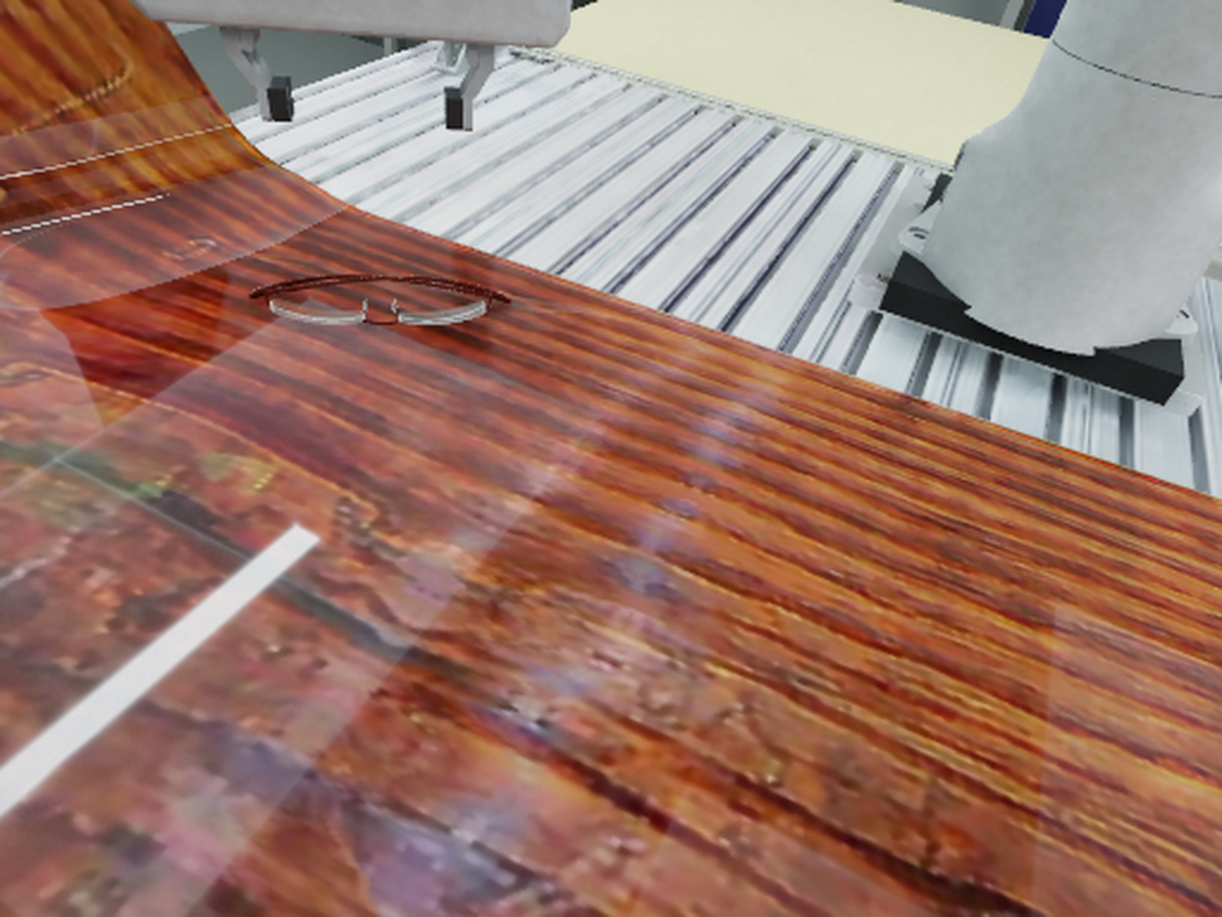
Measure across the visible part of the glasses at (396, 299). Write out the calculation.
Physical size ~ 13.9 cm
Edges: (265, 299), (513, 299)
Size in pixels = 513 - 265 = 248 px
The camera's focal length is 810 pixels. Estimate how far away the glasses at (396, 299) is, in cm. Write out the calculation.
Depth = focal length * physical size / size in pixels = 810 * 13.9 / 248 = 45.4 cm
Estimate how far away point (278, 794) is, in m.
0.266
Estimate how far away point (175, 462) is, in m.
0.368
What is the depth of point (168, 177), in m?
0.525
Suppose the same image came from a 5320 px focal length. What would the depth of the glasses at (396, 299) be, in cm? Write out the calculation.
Depth = focal length * physical size / size in pixels = 5320 * 13.9 / 248 = 298.2 cm
